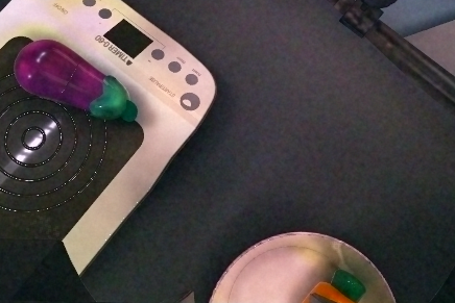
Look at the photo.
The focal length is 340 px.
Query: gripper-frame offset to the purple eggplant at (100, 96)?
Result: Approximately 88 millimetres left, 65 millimetres up and 80 millimetres forward.
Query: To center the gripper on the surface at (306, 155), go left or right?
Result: That's right.
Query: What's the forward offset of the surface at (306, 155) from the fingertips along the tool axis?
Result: Looks like 124 millimetres.
